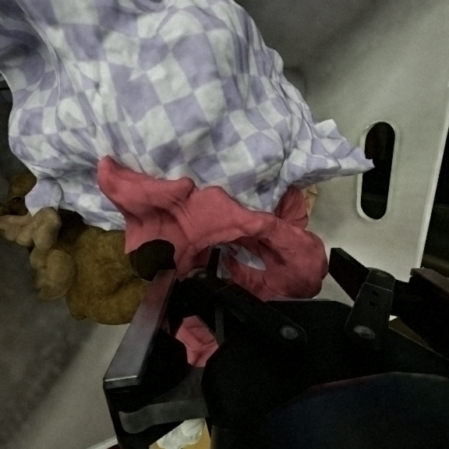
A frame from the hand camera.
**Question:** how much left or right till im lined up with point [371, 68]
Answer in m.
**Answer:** I'd say 0.096 m right.

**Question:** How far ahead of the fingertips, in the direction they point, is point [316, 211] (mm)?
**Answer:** About 146 mm along the axis.

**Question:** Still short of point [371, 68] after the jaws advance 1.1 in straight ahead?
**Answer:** yep

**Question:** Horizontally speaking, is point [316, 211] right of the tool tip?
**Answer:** yep

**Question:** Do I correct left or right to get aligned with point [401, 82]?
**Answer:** That's right.

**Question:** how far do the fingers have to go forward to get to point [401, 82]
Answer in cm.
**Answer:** 4.2 cm forward.

